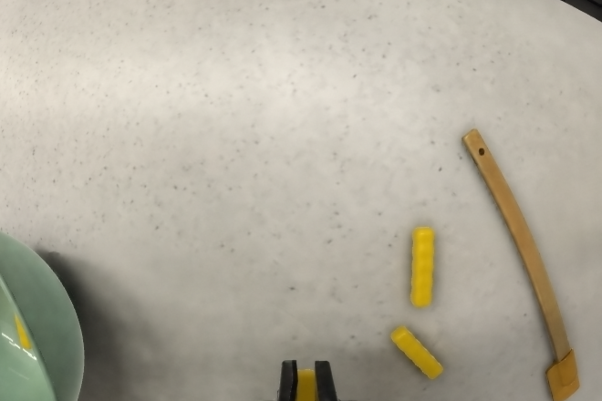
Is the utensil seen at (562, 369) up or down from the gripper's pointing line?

down

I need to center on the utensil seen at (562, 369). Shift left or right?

right

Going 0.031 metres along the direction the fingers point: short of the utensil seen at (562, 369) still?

yes

